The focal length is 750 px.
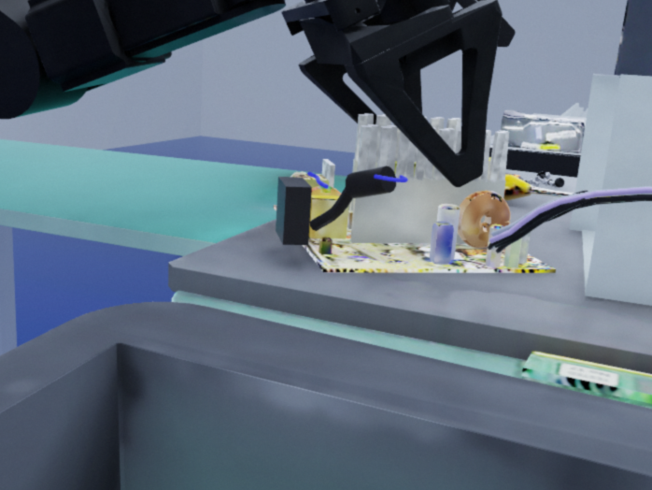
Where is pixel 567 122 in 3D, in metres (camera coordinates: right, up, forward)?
(0.298, 0.150, 0.932)

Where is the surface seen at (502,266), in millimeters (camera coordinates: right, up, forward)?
(81, -10, 346)

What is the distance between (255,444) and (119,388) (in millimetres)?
51

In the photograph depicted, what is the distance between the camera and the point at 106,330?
25.6cm

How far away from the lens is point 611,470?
7.72 inches

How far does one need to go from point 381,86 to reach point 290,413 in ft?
0.484

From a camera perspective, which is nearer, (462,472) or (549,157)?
(462,472)

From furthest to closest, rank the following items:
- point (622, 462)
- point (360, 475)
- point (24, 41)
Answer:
1. point (24, 41)
2. point (360, 475)
3. point (622, 462)

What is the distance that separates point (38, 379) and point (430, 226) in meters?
0.214

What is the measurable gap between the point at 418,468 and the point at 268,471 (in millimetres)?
49

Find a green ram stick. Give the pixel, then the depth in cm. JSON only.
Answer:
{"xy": [582, 372], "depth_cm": 25.1}

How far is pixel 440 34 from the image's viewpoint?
31.0 centimetres

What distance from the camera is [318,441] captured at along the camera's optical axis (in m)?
0.226

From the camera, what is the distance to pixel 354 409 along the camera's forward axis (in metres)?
0.220

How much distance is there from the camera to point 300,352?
0.823 ft

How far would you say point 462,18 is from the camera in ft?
1.019

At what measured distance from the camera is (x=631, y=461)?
19.7 cm

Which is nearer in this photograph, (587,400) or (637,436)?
(637,436)
